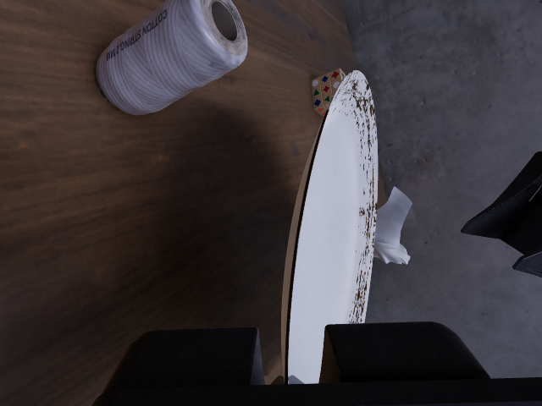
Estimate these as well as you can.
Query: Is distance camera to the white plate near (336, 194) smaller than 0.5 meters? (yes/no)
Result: yes
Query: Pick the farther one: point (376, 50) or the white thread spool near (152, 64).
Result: point (376, 50)
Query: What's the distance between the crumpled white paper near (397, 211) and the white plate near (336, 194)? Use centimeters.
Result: approx. 24.4 centimeters
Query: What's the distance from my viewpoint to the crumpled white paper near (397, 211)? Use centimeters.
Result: approx. 43.7 centimeters
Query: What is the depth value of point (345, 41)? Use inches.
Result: approx. 31.7 inches
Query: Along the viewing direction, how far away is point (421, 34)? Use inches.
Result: approx. 30.2 inches
